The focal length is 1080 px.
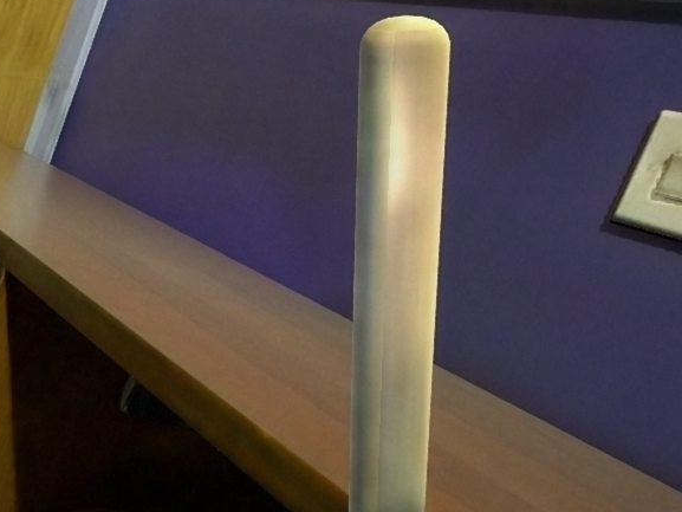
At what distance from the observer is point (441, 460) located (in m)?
0.439

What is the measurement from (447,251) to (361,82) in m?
0.784

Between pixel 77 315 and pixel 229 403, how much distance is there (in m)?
0.140

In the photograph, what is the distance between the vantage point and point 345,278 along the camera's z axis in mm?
1012

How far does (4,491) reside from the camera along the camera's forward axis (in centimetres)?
60.6

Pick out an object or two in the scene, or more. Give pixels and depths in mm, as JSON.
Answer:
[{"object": "wooden spoon", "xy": [383, 267], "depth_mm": 145}]

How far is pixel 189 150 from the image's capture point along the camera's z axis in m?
1.314

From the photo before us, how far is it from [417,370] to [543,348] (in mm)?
680

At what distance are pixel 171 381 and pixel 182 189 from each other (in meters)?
0.910

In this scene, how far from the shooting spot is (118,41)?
1570mm

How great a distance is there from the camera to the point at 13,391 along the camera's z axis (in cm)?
59.5

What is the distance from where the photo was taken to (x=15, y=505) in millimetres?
612

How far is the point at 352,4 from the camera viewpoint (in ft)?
3.732

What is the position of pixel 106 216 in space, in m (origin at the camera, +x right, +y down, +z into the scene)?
(-0.219, -0.037, 1.006)

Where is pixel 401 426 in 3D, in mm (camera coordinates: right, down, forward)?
(8, 24, 150)
